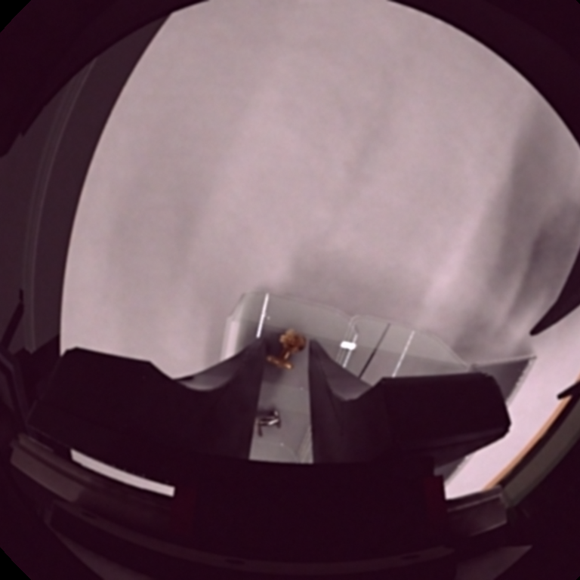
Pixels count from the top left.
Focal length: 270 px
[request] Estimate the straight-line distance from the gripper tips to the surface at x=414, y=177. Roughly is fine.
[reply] 11cm
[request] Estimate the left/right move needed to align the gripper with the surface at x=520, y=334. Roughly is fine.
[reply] right by 18cm
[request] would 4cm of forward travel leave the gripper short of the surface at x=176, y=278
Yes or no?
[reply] no
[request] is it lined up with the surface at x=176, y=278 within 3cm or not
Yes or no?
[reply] no
